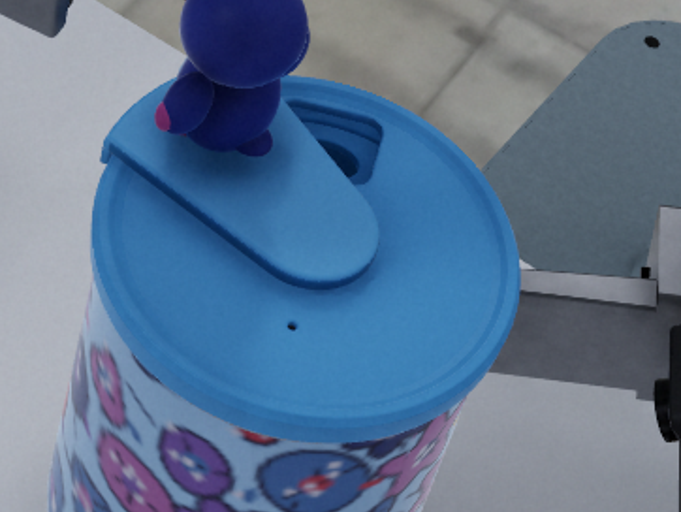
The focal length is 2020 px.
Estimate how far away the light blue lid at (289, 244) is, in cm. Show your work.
True size ≈ 8.1 cm
Edge pixels: (141, 99), (454, 406)
Size in the image = √((454 - 141)² + (406 - 99)²) = 438 px
Distance = focal length × true size / size in the image = 2020 × 8.1 / 438 = 37.4 cm
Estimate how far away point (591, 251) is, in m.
1.41
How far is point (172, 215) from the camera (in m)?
0.36
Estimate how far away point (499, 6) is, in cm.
208.1
